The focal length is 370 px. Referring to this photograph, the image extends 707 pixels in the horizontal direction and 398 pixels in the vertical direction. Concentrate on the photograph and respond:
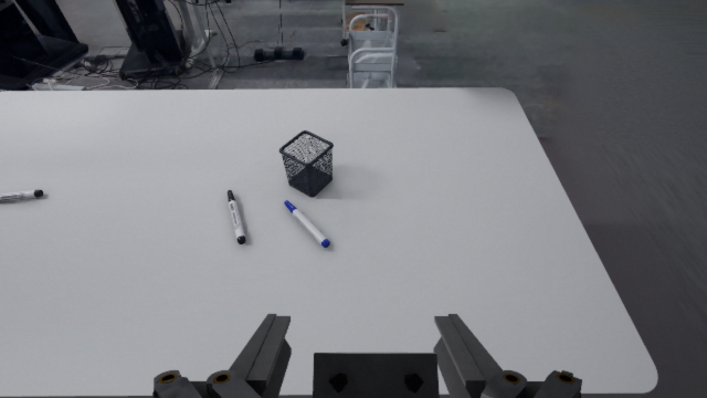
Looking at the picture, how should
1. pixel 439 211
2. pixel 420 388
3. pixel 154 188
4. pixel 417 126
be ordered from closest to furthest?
pixel 420 388 → pixel 439 211 → pixel 154 188 → pixel 417 126

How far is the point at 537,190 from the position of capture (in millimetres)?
760

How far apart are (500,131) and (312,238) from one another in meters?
0.528

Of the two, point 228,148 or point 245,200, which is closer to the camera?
point 245,200

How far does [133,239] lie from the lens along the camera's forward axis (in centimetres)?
68.6

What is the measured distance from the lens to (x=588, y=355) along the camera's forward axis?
0.543m

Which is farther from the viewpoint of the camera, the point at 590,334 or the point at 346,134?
the point at 346,134

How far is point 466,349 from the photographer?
16.4cm

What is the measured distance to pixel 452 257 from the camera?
2.153 feet

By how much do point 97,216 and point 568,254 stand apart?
878 mm

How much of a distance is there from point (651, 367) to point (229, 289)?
641 millimetres

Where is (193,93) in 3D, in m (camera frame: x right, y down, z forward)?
(-0.429, -0.284, 1.005)

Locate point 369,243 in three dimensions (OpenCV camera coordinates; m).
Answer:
(0.029, 0.081, 0.676)

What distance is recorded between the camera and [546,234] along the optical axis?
68.7 cm

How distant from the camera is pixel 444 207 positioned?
2.403 ft

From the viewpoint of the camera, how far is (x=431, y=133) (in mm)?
886

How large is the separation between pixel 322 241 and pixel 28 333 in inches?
18.45
